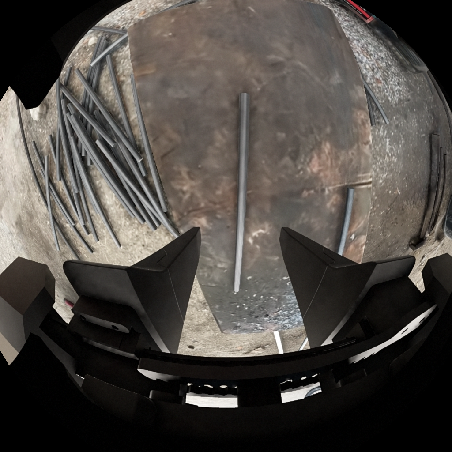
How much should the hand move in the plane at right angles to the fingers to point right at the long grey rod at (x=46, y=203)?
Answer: Left 280 mm / up 10 mm
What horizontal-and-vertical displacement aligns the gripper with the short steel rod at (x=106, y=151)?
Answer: Left 128 mm / up 59 mm
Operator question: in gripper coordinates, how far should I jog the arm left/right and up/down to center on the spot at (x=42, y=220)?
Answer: Left 331 mm / down 24 mm
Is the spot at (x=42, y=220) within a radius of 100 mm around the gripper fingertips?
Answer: No
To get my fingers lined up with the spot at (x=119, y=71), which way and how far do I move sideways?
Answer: Left 121 mm
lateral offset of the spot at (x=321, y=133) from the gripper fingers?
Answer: Right 53 mm
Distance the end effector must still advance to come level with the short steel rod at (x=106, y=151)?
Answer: 58 mm
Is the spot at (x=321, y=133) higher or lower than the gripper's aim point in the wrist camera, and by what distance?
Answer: Up 67 mm
